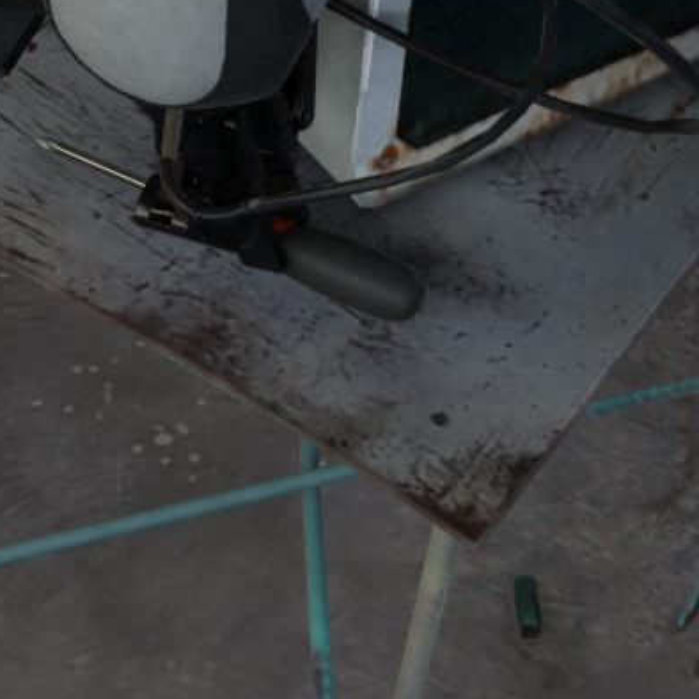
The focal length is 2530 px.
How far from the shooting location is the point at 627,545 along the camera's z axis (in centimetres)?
213.5

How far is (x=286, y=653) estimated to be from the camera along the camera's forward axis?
203.0 centimetres

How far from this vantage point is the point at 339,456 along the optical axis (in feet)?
3.713

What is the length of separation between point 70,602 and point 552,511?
1.374 feet

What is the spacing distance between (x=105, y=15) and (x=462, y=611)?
128.9 centimetres

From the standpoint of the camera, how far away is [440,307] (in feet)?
3.926

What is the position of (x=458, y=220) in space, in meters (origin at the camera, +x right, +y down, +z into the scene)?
(0.053, -0.062, 1.233)

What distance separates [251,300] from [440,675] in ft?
2.963

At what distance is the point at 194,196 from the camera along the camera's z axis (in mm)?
1064

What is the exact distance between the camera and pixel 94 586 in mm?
2056

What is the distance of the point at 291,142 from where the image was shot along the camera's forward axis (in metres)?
1.132

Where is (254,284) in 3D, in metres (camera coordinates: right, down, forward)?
(-0.044, -0.030, 1.187)

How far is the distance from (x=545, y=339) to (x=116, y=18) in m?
0.409

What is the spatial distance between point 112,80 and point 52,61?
419mm

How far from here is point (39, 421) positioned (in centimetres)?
216.3

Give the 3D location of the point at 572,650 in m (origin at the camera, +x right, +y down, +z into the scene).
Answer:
(0.182, 0.246, 2.057)

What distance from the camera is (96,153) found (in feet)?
4.049
